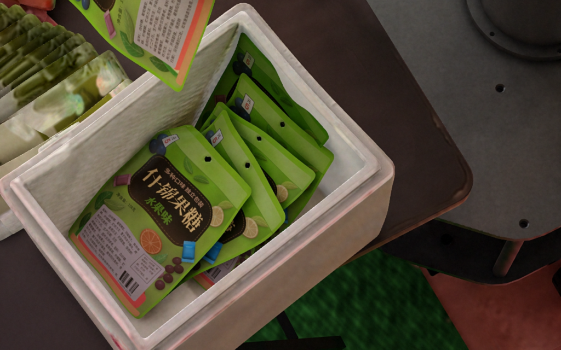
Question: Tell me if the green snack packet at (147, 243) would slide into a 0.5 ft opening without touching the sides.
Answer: Yes.

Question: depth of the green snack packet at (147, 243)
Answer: 4 ft.

